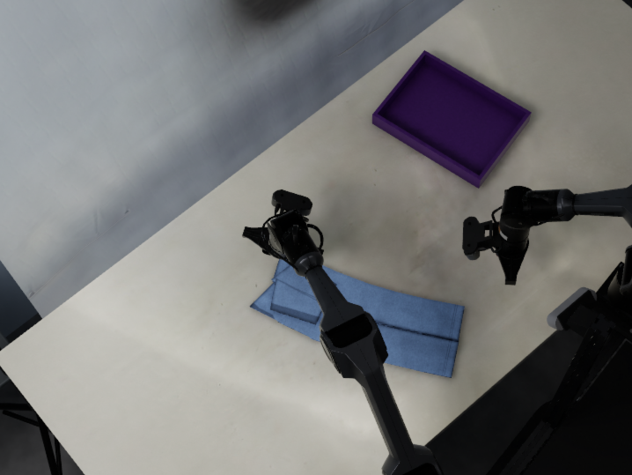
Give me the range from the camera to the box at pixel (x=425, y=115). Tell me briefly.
2.59 meters.
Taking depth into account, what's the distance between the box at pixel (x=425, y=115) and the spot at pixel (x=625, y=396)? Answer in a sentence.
It comes to 0.74 meters.
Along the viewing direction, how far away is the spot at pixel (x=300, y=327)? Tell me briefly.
Somewhere near 2.38 meters.
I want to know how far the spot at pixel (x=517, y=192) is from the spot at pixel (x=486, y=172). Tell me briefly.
Estimated: 0.40 meters.
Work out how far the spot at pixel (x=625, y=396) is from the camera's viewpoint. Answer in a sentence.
That's 2.32 meters.
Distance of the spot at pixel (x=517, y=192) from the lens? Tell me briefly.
Close to 2.09 meters.
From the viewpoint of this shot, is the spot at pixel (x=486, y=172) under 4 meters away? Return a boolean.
True
